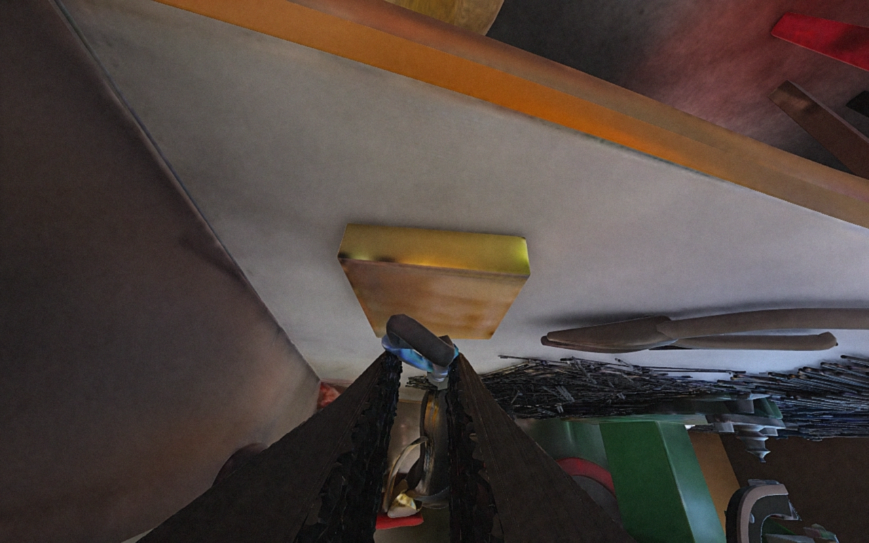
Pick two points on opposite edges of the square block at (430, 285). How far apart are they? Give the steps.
Physical size ~ 6.7 cm
Endpoints: (347, 279), (519, 292)
Size in pixels = sqrt((519 - 347)**2 + (292 - 279)**2) = 172 px
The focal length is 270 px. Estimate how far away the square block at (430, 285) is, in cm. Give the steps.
Depth = focal length * physical size / size in pixels = 270 * 6.7 / 172 = 10.5 cm
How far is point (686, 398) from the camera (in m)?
0.324
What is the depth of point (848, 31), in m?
0.490
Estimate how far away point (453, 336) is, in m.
0.149
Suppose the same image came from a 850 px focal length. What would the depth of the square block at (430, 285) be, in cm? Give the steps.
Depth = focal length * physical size / size in pixels = 850 * 6.7 / 172 = 33.1 cm
